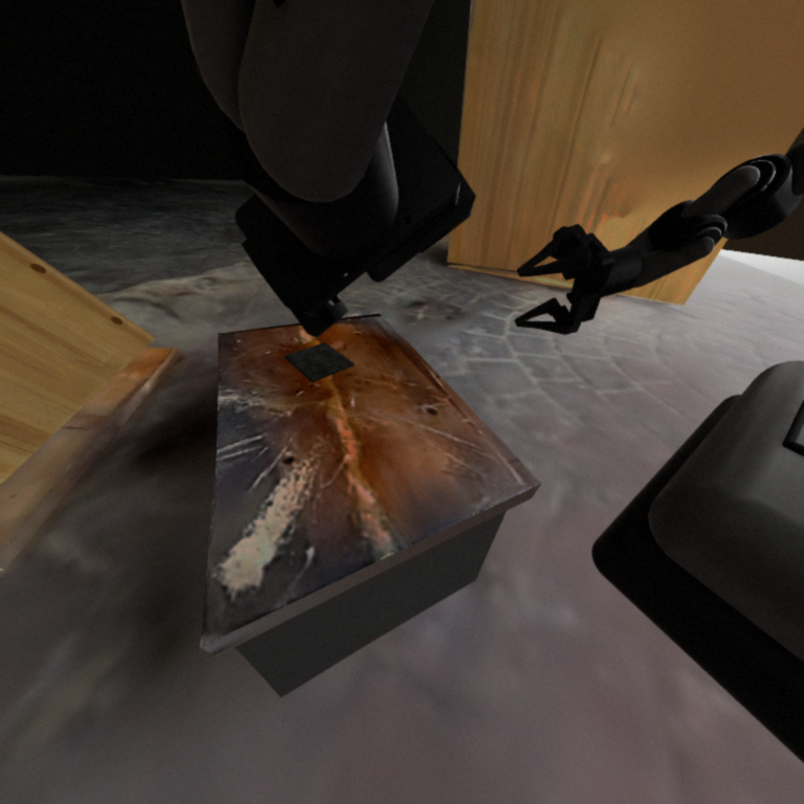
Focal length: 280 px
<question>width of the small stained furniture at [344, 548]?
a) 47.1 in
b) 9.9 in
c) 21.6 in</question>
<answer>b) 9.9 in</answer>
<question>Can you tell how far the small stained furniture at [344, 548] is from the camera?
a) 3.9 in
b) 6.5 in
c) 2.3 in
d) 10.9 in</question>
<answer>b) 6.5 in</answer>
